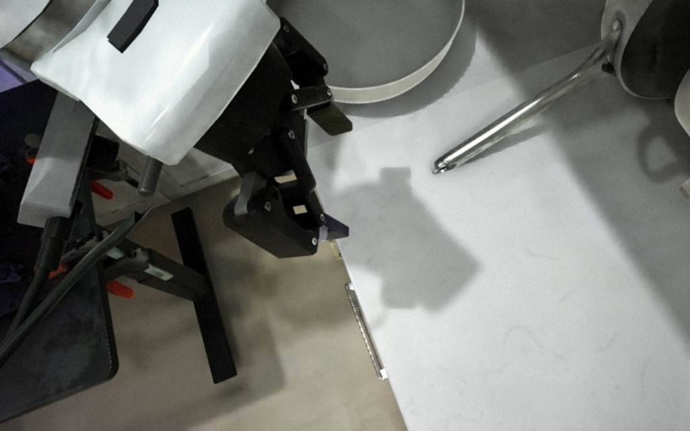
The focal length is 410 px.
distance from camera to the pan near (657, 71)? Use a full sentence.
Relative to the camera, the pan near (657, 71) sits at a depth of 50.7 cm.
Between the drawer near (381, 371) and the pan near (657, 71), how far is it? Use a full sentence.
Measured in 3D, the distance from the pan near (657, 71) to the drawer near (381, 371) is 52.1 cm.
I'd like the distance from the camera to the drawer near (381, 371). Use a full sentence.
In this image, the depth of the drawer near (381, 371) is roughly 56.6 cm.
